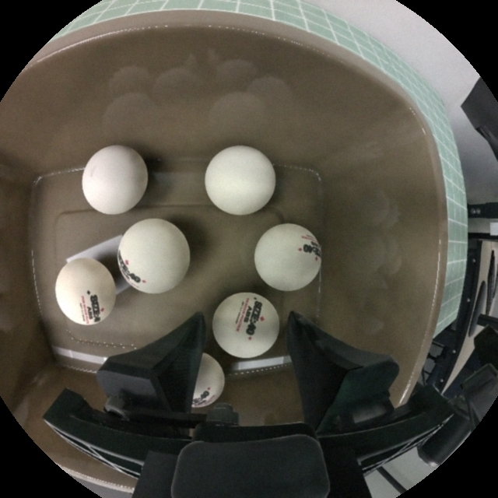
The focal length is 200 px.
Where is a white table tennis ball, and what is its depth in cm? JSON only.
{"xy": [227, 179], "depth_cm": 9.1}
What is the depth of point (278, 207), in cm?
13.8
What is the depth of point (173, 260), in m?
0.087
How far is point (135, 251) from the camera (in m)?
0.079
